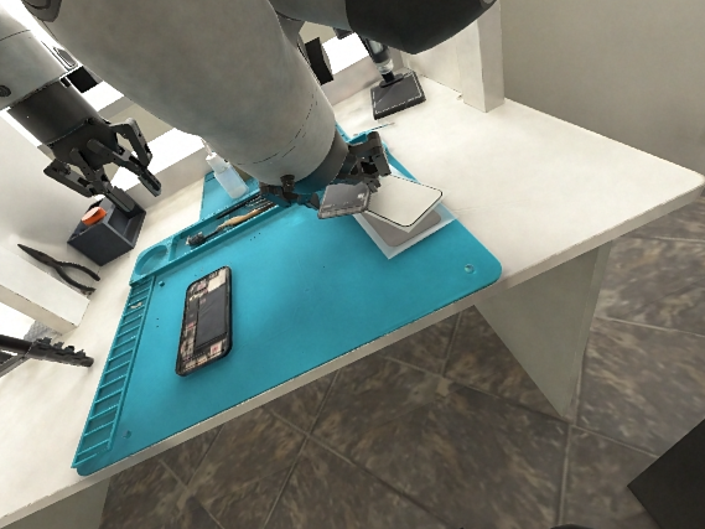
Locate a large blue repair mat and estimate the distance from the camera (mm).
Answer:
(346,296), 353 mm

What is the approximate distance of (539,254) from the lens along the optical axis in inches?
12.19

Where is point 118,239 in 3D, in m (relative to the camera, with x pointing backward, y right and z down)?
(-0.596, -0.465, -0.051)

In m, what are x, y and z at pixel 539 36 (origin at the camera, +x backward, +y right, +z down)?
(-1.460, 0.845, -1.049)

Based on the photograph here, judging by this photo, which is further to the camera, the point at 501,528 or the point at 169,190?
the point at 501,528

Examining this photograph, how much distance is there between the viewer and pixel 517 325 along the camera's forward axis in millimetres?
862

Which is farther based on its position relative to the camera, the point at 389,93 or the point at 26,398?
the point at 389,93

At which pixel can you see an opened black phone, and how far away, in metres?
[214, 300], 0.415 metres

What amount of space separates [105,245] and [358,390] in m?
0.867

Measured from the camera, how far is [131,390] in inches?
14.83

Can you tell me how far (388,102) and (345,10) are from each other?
0.499m

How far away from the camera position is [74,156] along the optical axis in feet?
1.228

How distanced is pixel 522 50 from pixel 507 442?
5.698ft

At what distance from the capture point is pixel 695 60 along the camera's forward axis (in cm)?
101.6

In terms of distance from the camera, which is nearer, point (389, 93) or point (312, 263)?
point (312, 263)

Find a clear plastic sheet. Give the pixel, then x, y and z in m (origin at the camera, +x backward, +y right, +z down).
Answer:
(379, 232), at (-0.384, 0.030, -0.041)

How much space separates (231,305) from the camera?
1.320ft

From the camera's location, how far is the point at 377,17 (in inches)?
5.28

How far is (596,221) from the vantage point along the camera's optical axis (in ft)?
1.020

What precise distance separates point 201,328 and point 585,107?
5.869 ft
